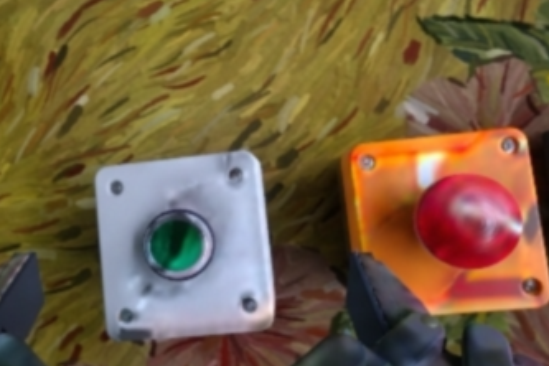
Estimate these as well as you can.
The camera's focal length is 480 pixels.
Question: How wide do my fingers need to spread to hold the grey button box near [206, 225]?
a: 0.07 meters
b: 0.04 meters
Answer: a

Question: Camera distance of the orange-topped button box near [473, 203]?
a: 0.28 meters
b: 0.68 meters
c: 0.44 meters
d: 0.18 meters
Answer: d

